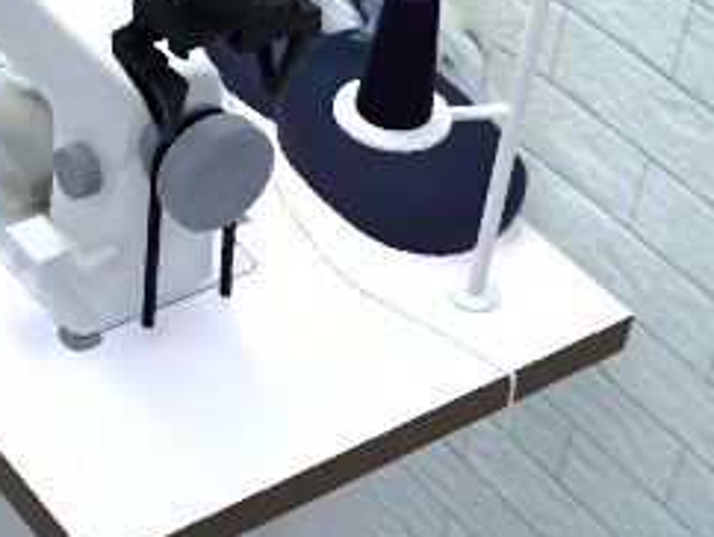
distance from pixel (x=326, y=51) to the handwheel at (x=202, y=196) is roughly 0.30 m
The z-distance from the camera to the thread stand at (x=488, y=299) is 1.65 m.
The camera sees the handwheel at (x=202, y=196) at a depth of 1.46 m.
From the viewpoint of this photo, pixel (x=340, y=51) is 1.71 m away.
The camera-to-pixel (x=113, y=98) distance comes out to 1.47 m.
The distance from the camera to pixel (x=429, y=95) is 1.48 m.
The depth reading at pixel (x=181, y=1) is 1.35 m.
